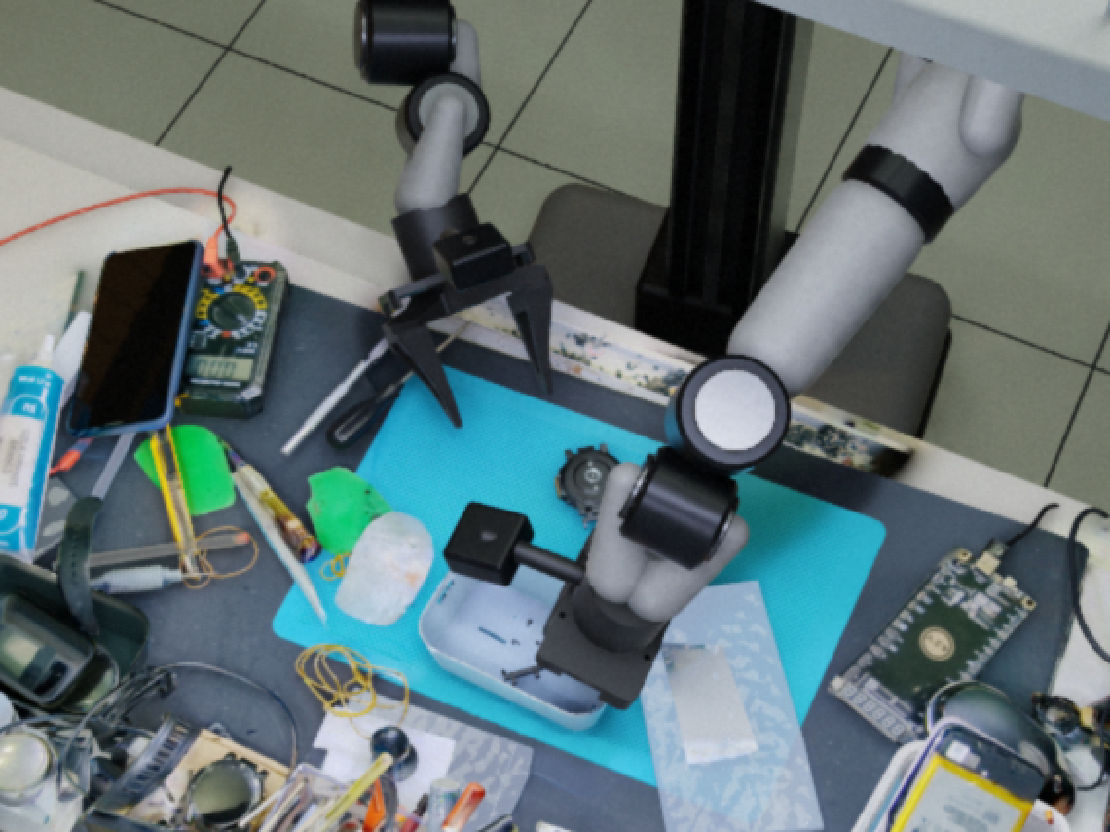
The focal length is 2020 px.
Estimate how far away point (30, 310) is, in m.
1.468
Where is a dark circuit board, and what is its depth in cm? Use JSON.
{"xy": [974, 632], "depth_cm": 132.6}
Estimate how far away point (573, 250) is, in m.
2.210
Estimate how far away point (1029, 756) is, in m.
1.252
